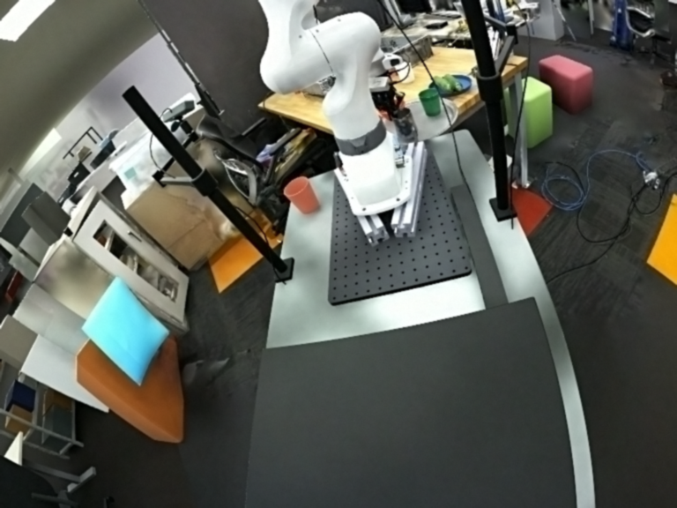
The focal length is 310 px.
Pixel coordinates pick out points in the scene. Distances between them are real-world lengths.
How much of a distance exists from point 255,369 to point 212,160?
1586 millimetres

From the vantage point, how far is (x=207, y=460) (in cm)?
134.2

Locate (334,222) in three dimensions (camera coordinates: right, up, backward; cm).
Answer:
(-1.0, 8.1, -80.1)

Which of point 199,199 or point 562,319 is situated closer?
point 562,319

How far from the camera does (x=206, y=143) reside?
2116 mm

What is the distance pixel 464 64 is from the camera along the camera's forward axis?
118.8 centimetres

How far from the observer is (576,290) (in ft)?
3.637

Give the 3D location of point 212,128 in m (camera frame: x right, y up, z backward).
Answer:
(-0.740, 0.740, -1.621)

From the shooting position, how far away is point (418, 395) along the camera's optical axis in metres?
0.390

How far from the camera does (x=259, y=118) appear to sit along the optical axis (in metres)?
2.129

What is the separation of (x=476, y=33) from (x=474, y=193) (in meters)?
0.405

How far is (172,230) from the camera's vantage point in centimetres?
222.9

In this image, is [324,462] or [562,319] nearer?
[324,462]

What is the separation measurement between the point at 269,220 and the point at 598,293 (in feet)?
7.355

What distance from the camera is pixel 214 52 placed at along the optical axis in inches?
66.59

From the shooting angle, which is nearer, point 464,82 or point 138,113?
point 138,113

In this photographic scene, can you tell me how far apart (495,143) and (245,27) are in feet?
6.743
